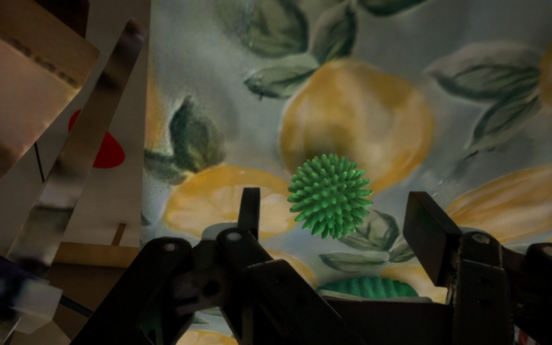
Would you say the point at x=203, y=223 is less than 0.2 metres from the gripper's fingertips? Yes.
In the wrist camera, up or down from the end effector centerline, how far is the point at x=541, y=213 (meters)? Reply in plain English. Should be 0.029 metres down.
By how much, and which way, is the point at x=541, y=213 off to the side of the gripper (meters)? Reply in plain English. Around 0.129 metres to the right.
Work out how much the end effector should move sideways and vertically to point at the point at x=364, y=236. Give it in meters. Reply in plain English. Correction is 0.031 metres to the right and 0.049 metres down.
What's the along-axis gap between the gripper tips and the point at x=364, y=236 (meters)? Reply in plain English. Close to 0.055 metres.
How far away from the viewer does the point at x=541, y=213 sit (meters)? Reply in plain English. It's roughly 0.227 metres from the lens.
